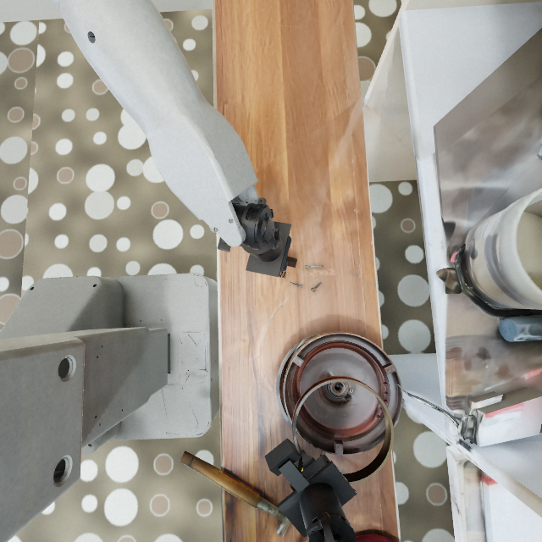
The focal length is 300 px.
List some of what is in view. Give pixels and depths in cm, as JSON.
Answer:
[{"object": "hammer", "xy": [245, 494], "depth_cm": 61.2}, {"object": "blue-grey cylinder", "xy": [508, 331], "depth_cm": 42.6}, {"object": "metal ring", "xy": [385, 447], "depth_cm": 53.2}, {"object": "small carton", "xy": [492, 418], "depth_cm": 39.4}, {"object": "dark brown scrap", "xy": [451, 286], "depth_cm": 44.5}]

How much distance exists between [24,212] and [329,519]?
5.049ft

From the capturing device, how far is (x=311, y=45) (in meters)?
0.77

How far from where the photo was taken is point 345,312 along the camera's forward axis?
68.2cm

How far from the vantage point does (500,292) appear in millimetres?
397

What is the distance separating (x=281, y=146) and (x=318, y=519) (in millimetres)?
721

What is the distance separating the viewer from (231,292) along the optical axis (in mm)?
695

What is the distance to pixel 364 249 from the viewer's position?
0.70m

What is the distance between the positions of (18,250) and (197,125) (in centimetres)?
132.0

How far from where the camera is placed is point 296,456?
427 mm

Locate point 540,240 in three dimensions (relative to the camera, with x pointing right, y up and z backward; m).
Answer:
(0.391, 0.045, -0.430)

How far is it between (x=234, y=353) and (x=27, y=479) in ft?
1.33

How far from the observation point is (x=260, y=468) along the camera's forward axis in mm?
644

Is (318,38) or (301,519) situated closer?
(301,519)

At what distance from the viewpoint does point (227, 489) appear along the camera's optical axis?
24.20 inches

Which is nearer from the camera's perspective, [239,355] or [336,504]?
[336,504]

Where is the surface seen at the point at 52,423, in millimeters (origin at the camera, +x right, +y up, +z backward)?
(-255, -178, -345)

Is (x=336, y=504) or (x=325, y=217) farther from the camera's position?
(x=325, y=217)
